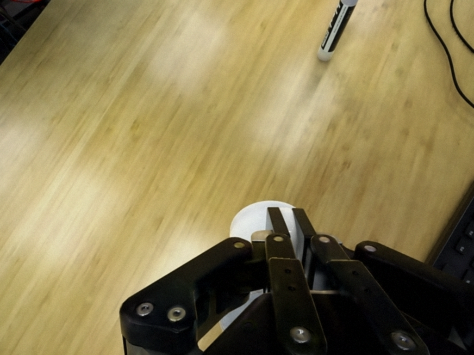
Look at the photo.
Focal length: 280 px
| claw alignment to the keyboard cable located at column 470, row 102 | Right by 231 mm, up by 67 mm |
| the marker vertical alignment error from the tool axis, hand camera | Up by 147 mm |
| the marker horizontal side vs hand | Right |
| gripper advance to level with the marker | 163 mm |
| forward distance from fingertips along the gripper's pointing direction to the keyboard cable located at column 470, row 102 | 169 mm |
